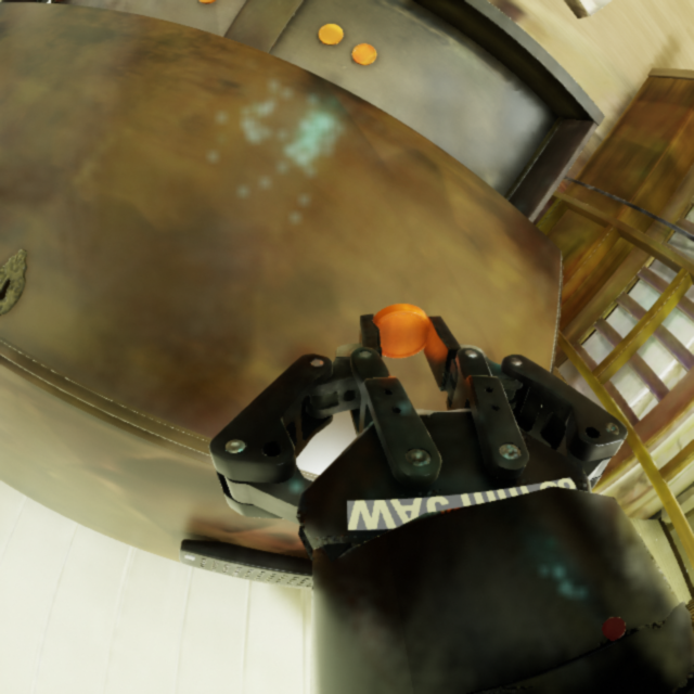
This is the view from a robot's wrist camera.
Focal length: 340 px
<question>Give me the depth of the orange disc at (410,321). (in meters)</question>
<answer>approx. 0.165 meters</answer>
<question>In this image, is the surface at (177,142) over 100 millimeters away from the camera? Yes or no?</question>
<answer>yes</answer>
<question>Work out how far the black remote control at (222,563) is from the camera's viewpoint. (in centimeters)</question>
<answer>approx. 26.8 centimeters</answer>
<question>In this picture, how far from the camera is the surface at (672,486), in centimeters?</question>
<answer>approx. 102.2 centimeters</answer>
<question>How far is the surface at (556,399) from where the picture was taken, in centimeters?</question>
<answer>approx. 10.7 centimeters</answer>
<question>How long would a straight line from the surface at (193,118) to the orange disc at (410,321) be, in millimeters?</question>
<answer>approx. 231 millimeters</answer>
